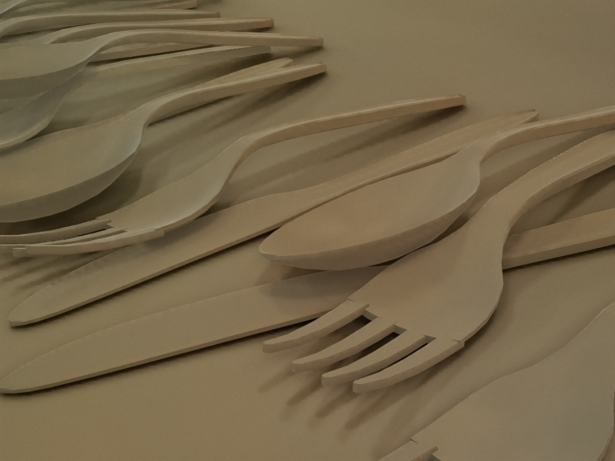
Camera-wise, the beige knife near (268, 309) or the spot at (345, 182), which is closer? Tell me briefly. Pretty sure it's the beige knife near (268, 309).
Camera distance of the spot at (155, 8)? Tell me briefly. That's 413 mm.
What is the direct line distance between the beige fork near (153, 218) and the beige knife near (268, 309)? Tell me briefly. Close to 50 mm.
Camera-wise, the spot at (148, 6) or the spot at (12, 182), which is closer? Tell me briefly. The spot at (12, 182) is closer.
